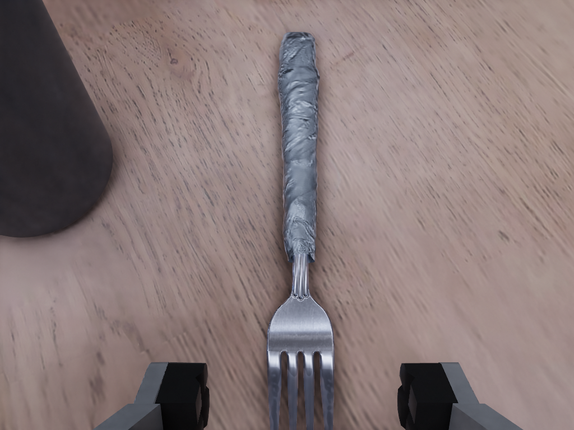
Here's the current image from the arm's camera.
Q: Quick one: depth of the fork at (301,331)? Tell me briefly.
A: Maybe 20.0 cm.
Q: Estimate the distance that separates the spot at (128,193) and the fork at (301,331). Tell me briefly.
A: About 9.7 cm apart.
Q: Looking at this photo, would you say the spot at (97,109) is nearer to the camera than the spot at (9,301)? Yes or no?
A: no
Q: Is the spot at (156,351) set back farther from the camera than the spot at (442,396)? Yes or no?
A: yes
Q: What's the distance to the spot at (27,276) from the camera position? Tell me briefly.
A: It's 21.2 cm away.
